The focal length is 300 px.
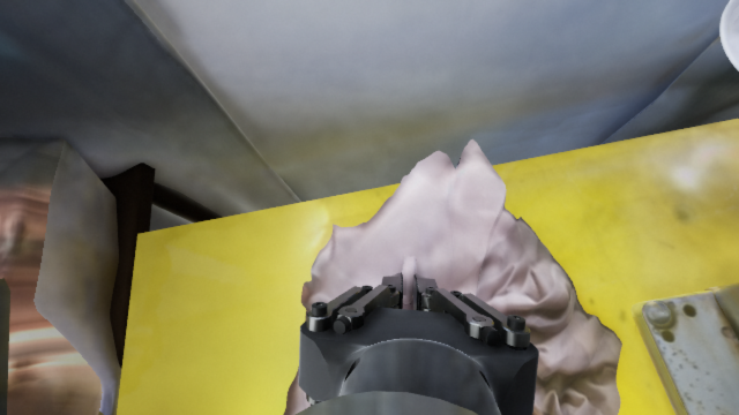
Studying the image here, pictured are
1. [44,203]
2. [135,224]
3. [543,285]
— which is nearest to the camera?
[543,285]

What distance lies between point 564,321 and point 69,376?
0.49 meters

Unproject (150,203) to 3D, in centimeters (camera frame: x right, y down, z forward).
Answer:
(-34.2, -0.6, 47.0)

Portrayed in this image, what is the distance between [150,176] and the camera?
48.1 centimetres

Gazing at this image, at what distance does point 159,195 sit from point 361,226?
0.46 meters

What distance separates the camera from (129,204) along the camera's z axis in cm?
44.5

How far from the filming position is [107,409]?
33.8 cm

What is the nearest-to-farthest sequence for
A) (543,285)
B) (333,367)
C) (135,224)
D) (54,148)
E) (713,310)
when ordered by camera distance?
(333,367) < (543,285) < (713,310) < (54,148) < (135,224)

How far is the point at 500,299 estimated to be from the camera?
0.24 metres

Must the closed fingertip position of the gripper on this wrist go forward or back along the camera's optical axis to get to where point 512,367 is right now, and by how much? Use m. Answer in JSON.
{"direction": "back", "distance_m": 0.131}

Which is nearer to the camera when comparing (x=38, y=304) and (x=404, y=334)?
(x=404, y=334)

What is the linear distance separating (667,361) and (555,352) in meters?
0.12

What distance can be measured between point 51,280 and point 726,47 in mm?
684

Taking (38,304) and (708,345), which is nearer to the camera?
(708,345)

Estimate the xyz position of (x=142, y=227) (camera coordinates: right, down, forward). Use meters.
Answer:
(-0.335, 0.030, 0.444)

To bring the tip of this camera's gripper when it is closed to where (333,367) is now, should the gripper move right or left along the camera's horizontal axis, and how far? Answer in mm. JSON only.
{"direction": "left", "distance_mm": 42}

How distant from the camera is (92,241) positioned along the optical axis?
37.9cm

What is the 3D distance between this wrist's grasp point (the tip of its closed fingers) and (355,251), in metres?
0.04

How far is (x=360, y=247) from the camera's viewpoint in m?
0.24

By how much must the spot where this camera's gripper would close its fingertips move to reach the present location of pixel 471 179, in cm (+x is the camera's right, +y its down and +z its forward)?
(5.9, -7.8, 2.6)

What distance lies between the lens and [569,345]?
0.27m

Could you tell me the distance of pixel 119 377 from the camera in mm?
360

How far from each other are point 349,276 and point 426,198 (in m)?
0.09

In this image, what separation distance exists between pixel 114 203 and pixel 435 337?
521mm

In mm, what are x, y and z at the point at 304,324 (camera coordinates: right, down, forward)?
(-27, 48, 124)

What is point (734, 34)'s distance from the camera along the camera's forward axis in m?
0.27

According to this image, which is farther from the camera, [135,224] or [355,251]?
[135,224]
